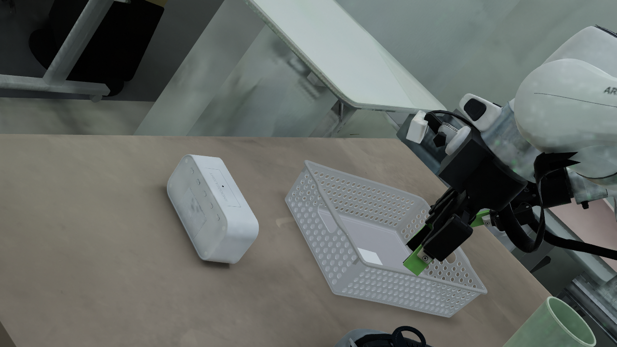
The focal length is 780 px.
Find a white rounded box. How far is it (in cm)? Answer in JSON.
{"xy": [221, 214], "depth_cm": 91.3}
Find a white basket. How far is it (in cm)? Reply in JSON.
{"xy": [355, 263], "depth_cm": 103.7}
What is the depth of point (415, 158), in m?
1.75
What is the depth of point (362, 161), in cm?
152.5
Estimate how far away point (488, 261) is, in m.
1.54
